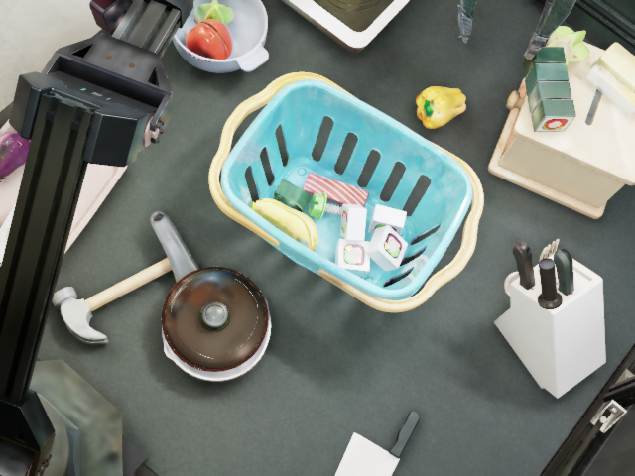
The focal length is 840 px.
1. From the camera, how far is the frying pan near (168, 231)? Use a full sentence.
In camera coordinates, the frying pan near (168, 231) has a depth of 93.4 centimetres.
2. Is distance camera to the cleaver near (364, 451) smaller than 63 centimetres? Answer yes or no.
No
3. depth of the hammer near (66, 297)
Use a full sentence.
The distance from the camera to the hammer near (66, 297) is 91.1 centimetres.
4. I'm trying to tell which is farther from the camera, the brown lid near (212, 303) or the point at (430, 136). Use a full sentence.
Checking the brown lid near (212, 303) against the point at (430, 136), the farther from the camera turns out to be the point at (430, 136).
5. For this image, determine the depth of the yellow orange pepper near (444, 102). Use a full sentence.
Along the camera's viewing axis, the yellow orange pepper near (444, 102) is 101.6 centimetres out.
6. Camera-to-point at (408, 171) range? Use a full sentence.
Along the camera's viewing axis, the point at (408, 171) is 94.6 centimetres out.
